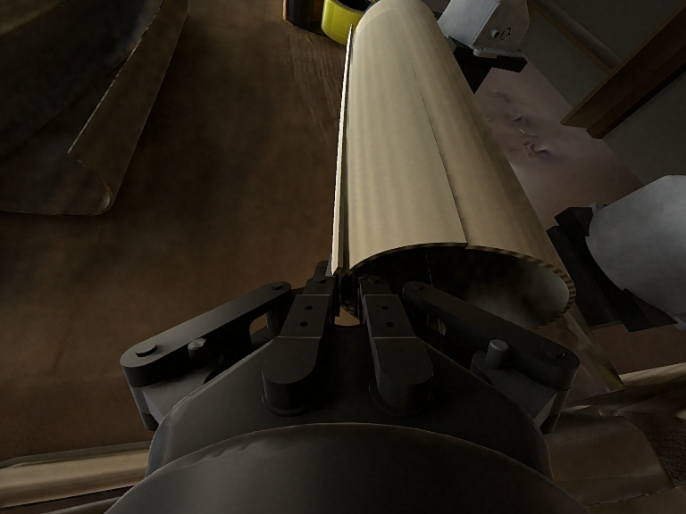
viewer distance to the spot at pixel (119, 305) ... 20 cm
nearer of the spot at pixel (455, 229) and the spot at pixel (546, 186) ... The spot at pixel (455, 229)
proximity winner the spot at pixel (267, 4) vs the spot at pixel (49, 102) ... The spot at pixel (49, 102)
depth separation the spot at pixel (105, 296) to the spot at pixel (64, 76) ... 3 cm
